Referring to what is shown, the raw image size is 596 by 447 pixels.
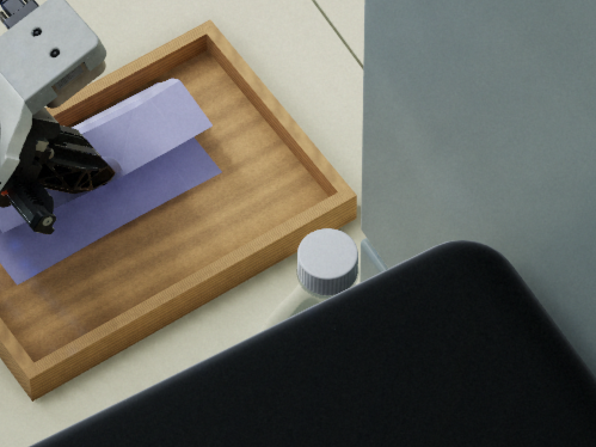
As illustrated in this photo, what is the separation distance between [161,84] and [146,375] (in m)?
0.190

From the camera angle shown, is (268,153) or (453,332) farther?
(268,153)

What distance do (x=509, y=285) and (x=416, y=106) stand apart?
0.398ft

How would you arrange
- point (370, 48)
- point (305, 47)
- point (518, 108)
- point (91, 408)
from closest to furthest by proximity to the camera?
point (518, 108) < point (370, 48) < point (91, 408) < point (305, 47)

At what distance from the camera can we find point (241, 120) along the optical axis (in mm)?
2137

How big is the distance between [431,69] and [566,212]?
119 mm

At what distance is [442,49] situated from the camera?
1.640 meters

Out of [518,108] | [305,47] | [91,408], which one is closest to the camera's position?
[518,108]

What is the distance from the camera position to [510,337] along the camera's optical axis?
5.292 feet

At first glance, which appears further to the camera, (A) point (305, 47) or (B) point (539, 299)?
(A) point (305, 47)

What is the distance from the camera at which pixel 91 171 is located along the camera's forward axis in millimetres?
2024

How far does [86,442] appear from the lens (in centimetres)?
158.4

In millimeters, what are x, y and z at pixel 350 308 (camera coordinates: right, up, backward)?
(24, -40, -1624)

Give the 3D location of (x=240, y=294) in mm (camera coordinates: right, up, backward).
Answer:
(-34, -42, -2076)

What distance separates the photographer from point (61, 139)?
6.656 feet

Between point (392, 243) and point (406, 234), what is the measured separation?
0.029 m

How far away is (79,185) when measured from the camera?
6.644 ft

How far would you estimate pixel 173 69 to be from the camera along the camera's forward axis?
215.9 centimetres

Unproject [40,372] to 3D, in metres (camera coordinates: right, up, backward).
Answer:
(-0.150, -0.086, -2.016)

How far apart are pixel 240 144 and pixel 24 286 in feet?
0.539

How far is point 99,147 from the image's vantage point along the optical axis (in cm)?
207.4

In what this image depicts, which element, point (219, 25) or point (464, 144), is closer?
point (464, 144)

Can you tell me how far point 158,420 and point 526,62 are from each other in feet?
0.768
